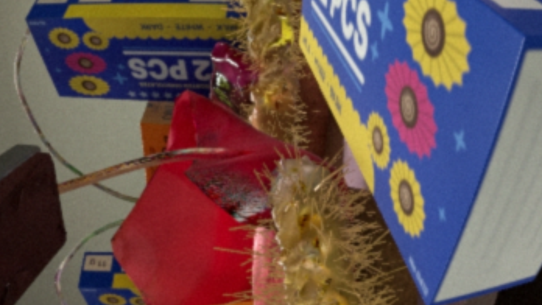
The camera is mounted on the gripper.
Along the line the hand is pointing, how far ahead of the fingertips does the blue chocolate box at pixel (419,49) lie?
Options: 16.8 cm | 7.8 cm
7.8 cm

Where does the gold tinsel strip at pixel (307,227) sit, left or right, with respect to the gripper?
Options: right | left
left

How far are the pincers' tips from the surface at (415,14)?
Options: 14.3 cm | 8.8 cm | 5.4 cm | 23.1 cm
8.8 cm

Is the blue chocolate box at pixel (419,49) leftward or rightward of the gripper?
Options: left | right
right

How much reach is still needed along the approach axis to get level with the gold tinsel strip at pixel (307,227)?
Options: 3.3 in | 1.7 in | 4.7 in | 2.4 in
4.7 in

